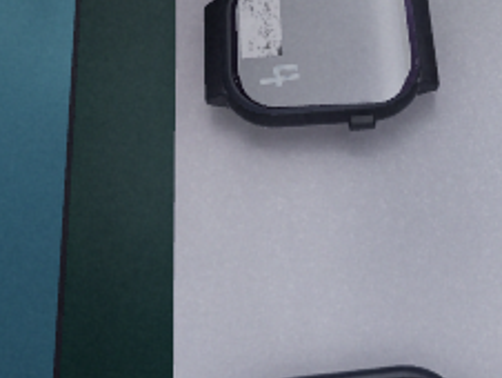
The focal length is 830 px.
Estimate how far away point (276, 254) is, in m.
0.191
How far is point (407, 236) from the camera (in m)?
0.194
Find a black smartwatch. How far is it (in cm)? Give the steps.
Location: (378, 67)
Edges: (204, 47), (435, 47)
Size in the image = 435 - 204 = 231 px
Real size: about 5.6 cm
Distance from the camera = focal length * real size / size in the image = 830 * 5.6 / 231 = 20.1 cm
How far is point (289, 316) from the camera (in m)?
0.186
